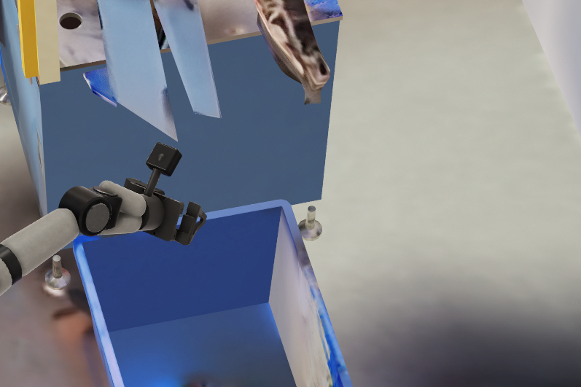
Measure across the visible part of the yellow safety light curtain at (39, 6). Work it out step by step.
Physical span ≈ 6.6 cm
Endpoints: (18, 8), (56, 6)
Span in the image = √((56 - 18)² + (8 - 6)²) = 38 px
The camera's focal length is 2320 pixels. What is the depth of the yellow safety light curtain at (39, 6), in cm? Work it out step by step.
Distance from the camera = focal length × physical span / span in the image = 2320 × 6.6 / 38 = 402.9 cm
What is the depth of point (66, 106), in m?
4.254
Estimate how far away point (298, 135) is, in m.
4.487
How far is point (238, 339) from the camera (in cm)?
458.9
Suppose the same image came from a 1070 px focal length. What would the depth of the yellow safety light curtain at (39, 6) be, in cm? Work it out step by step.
Distance from the camera = focal length × physical span / span in the image = 1070 × 6.6 / 38 = 185.8 cm
